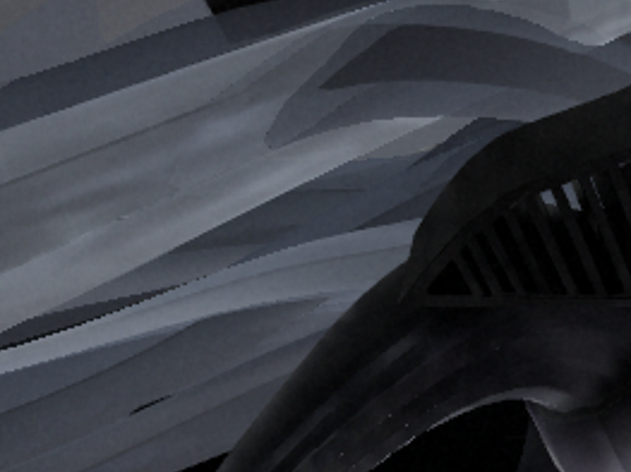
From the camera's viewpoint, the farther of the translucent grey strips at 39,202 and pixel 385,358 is the translucent grey strips at 39,202.
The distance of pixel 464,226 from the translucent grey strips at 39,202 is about 11.5 cm.
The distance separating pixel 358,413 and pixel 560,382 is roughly 2.6 cm.
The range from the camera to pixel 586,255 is 6.4 cm.
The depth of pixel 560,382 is 7.6 cm.
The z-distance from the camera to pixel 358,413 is 7.5 cm.
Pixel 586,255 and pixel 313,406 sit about 3.9 cm from each other.
